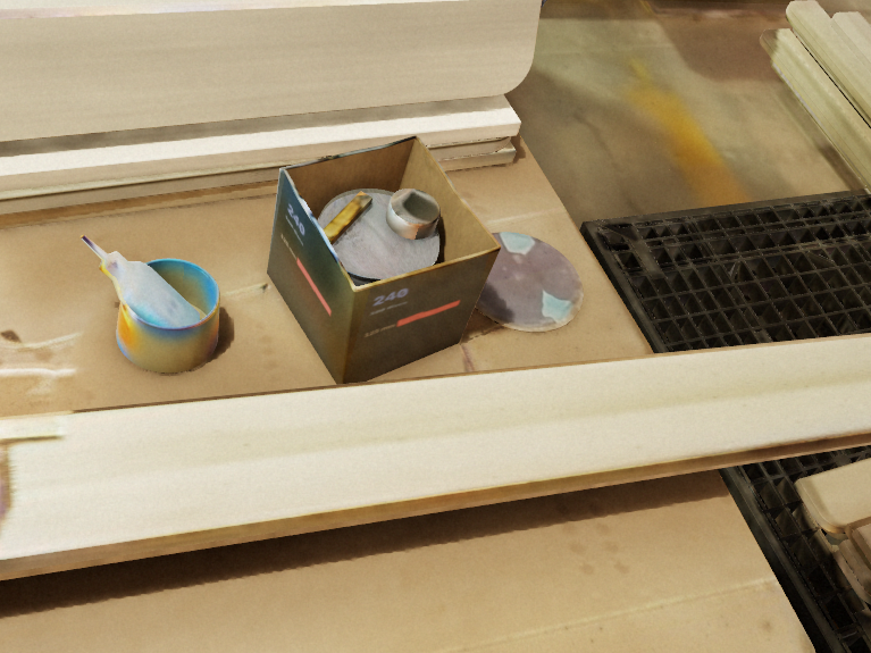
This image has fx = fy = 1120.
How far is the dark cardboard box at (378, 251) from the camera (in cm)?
92.2
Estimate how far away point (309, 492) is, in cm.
74.4
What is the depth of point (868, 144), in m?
2.407
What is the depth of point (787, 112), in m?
2.782
